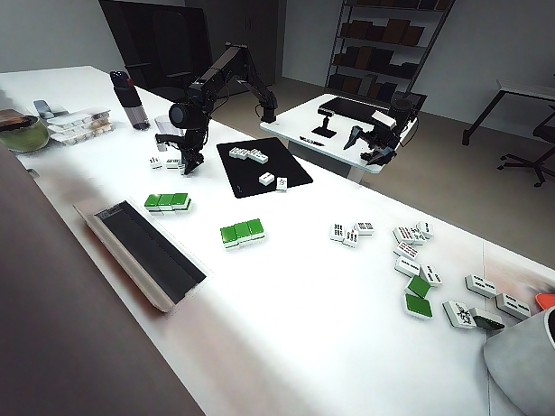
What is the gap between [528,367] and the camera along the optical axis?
265mm

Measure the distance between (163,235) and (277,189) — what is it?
0.350 m

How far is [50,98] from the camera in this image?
106.7cm

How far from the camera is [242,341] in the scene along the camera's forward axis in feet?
1.097

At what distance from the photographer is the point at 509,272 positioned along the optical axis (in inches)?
18.38

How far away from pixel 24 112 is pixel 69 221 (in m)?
0.954

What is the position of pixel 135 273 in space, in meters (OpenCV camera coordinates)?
(-0.299, 0.140, 0.397)

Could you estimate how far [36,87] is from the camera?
3.887 ft

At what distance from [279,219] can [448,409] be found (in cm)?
46.1

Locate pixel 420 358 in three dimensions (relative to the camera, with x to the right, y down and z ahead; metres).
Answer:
(0.258, 0.271, 0.332)

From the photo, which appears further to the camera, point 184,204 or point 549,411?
point 184,204

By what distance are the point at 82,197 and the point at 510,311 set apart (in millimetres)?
1103

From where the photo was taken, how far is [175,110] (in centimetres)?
50.8

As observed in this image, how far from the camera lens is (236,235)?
441 mm

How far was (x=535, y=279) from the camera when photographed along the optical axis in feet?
1.506

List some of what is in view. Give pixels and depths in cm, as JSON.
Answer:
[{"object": "drinking bottle", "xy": [124, 93], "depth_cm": 76.1}, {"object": "black mat", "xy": [240, 184], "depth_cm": 63.6}, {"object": "bird mahjong tile", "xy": [465, 321], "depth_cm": 35.9}]

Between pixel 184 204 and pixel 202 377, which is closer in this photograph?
pixel 202 377

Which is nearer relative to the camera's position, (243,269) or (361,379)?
(361,379)
